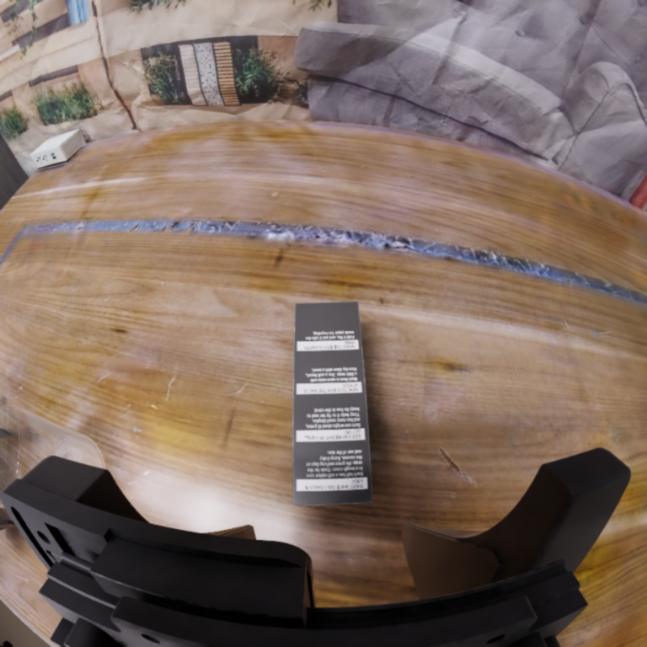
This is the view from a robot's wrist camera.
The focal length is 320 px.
(1) The golf ball box at (345, 478): how wide?
Solution: About 43mm
(2) For this image, determine the depth of the golf ball box at (345, 478).
Solution: About 159mm
